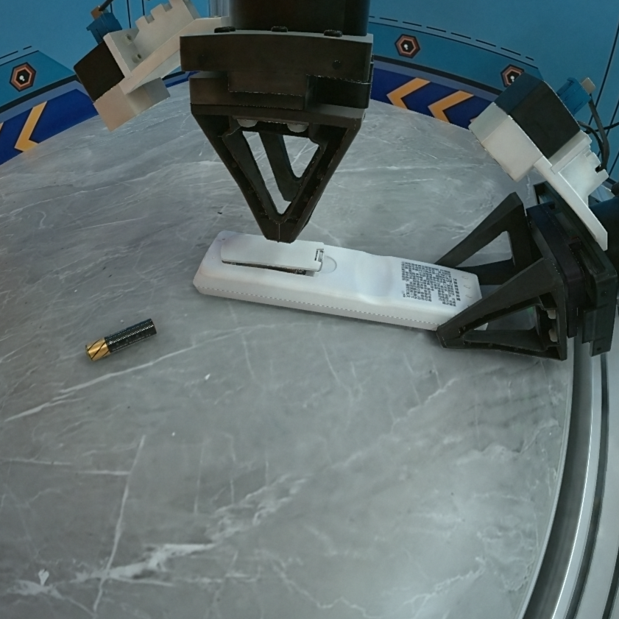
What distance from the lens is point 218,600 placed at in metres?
0.114

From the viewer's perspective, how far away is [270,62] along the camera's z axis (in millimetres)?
97

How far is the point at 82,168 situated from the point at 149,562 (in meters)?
0.401

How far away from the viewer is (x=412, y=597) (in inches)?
4.72

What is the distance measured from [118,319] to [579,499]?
30.0 centimetres

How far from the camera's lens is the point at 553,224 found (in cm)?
17.0

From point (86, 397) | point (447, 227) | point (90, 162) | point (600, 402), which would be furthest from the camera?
point (90, 162)

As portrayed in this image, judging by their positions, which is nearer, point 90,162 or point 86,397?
point 86,397

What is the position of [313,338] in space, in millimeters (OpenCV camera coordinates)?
(3, 17, 210)

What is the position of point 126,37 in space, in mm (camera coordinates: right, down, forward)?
(-82, -128, 121)

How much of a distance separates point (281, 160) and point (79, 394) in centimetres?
17.3

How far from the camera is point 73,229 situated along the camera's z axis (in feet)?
0.864

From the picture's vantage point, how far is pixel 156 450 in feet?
0.511

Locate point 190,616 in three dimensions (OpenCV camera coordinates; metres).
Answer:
(-0.046, 0.127, 0.107)

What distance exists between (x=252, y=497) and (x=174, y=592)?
5.7 centimetres

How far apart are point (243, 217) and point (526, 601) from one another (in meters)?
0.325

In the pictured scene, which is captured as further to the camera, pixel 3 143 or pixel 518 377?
pixel 3 143

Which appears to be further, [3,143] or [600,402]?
[3,143]

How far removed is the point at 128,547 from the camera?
0.122 metres

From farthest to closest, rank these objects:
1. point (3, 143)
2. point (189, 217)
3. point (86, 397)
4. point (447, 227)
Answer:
point (3, 143)
point (447, 227)
point (189, 217)
point (86, 397)

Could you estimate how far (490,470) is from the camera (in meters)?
0.162

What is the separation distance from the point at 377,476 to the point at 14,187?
0.471m

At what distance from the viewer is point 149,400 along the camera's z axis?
0.567 ft
